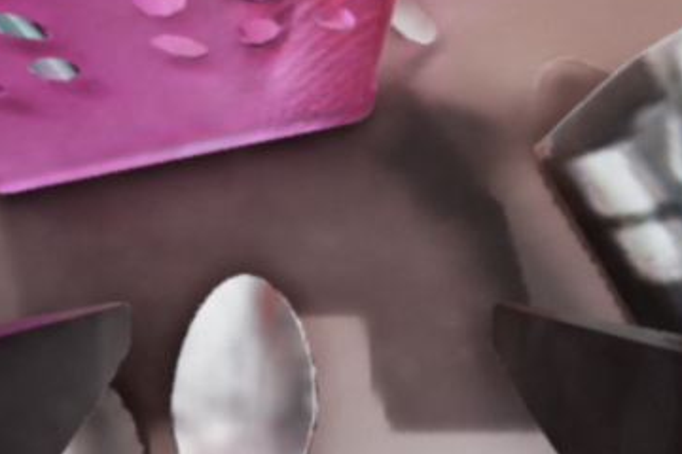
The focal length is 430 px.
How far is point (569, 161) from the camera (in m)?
0.13
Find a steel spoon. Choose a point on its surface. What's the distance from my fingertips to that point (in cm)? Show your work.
Where the fingertips would meet: at (311, 328), depth: about 10.2 cm
Steel spoon: at (239, 360), depth: about 11.7 cm
Forward = object depth - fingertip depth = 11.7 - 10.2 = 1.5 cm
Right of the fingertips: about -2.0 cm
Down from the fingertips: about 1.4 cm
Straight-line distance = sqrt(forward^2 + right^2 + down^2) = sqrt(1.5^2 + (-2.0)^2 + 1.4^2) = 2.9 cm
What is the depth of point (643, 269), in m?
0.11
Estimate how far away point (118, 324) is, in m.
0.10
